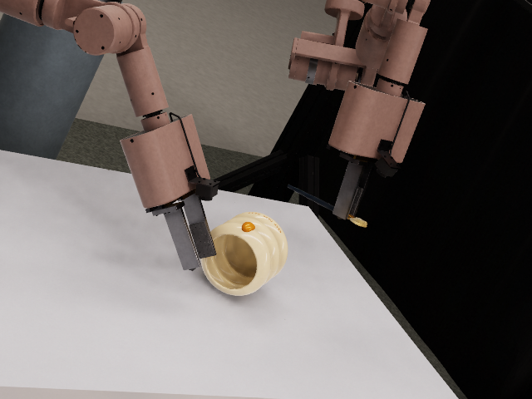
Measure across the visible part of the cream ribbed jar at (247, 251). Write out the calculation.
Real size ≈ 12.8 cm
Endpoints: (206, 275), (283, 232)
Size in the image = √((283 - 206)² + (275 - 232)²) = 88 px
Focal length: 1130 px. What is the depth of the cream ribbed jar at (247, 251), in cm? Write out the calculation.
Depth = focal length × real size / size in the image = 1130 × 12.8 / 88 = 164.4 cm
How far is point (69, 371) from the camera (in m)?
1.283
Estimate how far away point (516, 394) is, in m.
2.916
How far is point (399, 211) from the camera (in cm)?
334.5
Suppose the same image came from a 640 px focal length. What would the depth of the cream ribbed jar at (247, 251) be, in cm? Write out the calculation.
Depth = focal length × real size / size in the image = 640 × 12.8 / 88 = 93.1 cm
